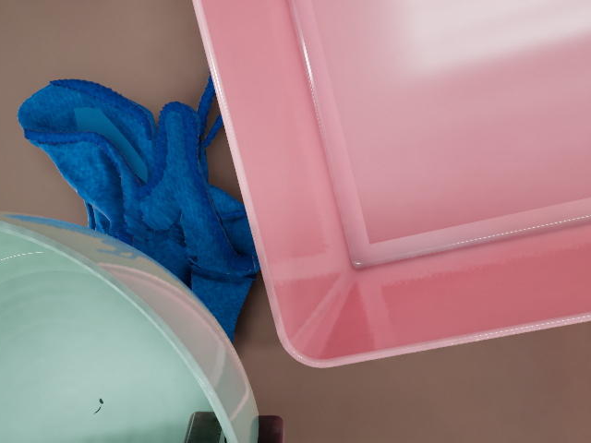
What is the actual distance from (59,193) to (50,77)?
0.054 meters

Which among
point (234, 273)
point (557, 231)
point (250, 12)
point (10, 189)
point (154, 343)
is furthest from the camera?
point (10, 189)

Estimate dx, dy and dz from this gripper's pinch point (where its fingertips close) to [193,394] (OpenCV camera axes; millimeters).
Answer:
(-14, -11, 19)

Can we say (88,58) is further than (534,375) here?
Yes

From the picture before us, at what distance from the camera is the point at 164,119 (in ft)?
1.017

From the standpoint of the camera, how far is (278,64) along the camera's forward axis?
0.284 m

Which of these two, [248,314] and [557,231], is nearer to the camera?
[557,231]

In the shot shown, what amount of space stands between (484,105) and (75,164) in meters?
0.165

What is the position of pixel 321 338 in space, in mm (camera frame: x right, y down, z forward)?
(9, 39, 248)

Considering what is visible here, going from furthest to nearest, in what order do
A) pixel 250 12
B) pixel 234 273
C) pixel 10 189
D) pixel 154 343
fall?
1. pixel 10 189
2. pixel 234 273
3. pixel 250 12
4. pixel 154 343

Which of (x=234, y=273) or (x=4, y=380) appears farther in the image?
(x=234, y=273)

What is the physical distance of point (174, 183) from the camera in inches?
12.29

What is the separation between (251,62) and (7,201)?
170 millimetres

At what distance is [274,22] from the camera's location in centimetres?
29.1

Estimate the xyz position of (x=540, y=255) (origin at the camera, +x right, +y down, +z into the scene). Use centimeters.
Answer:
(9.1, 1.3, 27.7)

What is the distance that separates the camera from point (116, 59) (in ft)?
1.113

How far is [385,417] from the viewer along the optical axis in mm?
338

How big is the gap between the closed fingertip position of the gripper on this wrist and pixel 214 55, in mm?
121

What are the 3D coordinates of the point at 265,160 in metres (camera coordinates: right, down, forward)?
(-0.010, -0.020, 0.248)

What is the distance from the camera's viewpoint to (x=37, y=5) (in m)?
0.343

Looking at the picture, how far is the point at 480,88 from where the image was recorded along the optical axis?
305mm

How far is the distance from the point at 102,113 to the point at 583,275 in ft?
0.611

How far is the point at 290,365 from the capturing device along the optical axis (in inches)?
13.52

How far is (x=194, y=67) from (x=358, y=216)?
99mm

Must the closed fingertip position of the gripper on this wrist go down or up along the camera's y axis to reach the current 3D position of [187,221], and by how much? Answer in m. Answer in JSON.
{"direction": "up", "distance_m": 0.053}

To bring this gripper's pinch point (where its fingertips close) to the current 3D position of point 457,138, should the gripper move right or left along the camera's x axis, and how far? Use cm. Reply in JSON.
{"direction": "right", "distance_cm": 7.8}

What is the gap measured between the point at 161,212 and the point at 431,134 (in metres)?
0.117
